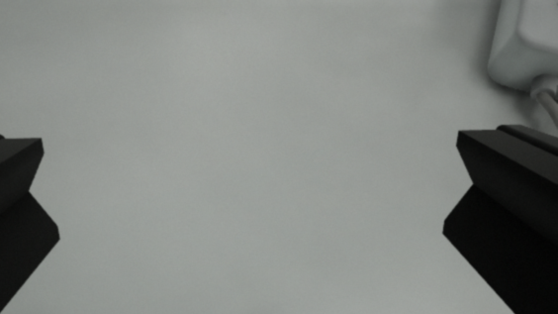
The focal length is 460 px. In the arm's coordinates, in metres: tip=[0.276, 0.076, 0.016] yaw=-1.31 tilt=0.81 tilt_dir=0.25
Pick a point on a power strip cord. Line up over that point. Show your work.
Power strip cord: at (545, 101)
Going straight down, the gripper lands at: (247, 284)
Gap right in the picture ≈ 0.150 m
Gap up in the picture ≈ 0.087 m
Picture right, in the arm's axes = (cos(yaw), sin(yaw)) = (cos(-1.31), sin(-1.31)) = (0.258, -0.966)
Picture up, in the arm's axes = (-sin(yaw), cos(yaw)) = (0.966, 0.258)
Move = gap right * picture right + gap up * picture up = 0.150 * (0.258, -0.966) + 0.087 * (0.966, 0.258) = (0.123, -0.122) m
Target = tip + move = (0.276, 0.076) + (0.123, -0.122) = (0.399, -0.046) m
Distance to move = sqrt(0.123^2 + (-0.122)^2) = 0.173 m
Lined up before moving (within 0.02 m)? 0.173 >= 0.02, so no
